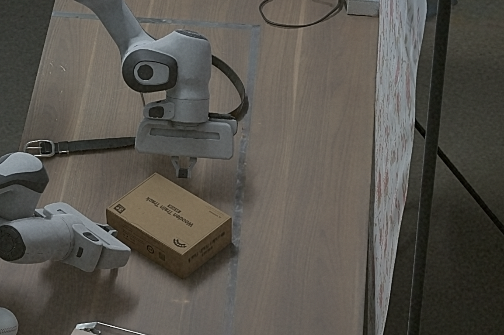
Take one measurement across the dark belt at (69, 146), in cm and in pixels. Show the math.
Real size ≈ 21.6 cm
Endpoints: (23, 148), (127, 145)
Size in pixels = sqrt((127 - 23)^2 + (148 - 145)^2) = 104 px
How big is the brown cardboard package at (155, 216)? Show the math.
Real size ≈ 22.1 cm
Endpoints: (122, 196), (215, 253)
Size in pixels = sqrt((215 - 122)^2 + (253 - 196)^2) = 109 px
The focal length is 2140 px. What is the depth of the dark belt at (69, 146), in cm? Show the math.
Depth = focal length * real size / size in pixels = 2140 * 21.6 / 104 = 444.5 cm
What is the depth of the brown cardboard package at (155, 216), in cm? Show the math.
Depth = focal length * real size / size in pixels = 2140 * 22.1 / 109 = 433.9 cm
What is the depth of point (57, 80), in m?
4.636
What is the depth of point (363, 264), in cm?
422.6
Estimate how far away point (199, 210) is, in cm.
423.8
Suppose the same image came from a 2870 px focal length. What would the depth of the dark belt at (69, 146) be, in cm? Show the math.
Depth = focal length * real size / size in pixels = 2870 * 21.6 / 104 = 596.1 cm
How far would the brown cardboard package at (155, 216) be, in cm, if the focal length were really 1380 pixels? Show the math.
Depth = focal length * real size / size in pixels = 1380 * 22.1 / 109 = 279.8 cm
